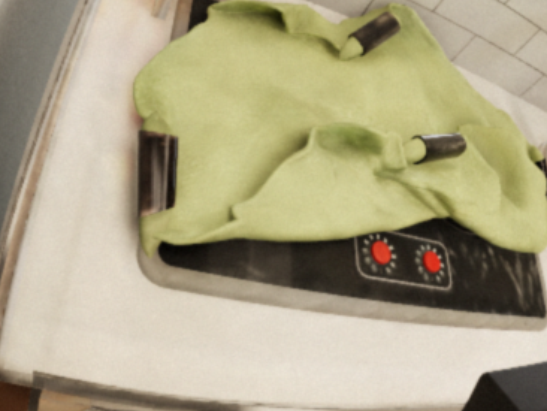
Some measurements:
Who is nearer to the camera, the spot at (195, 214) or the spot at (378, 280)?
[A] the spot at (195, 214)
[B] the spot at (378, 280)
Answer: [A] the spot at (195, 214)
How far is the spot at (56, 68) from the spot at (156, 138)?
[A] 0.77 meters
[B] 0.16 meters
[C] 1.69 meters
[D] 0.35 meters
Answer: [A] 0.77 meters
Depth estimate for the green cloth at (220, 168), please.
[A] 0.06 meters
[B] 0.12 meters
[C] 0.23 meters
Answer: [C] 0.23 meters
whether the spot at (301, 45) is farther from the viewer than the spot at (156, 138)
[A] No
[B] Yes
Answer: [B] Yes
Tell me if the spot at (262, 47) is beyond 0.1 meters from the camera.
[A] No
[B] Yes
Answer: [B] Yes
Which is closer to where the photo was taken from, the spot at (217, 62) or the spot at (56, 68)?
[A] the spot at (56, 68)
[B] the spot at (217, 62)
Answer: [B] the spot at (217, 62)
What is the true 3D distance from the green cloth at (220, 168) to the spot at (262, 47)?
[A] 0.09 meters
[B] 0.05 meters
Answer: [A] 0.09 meters
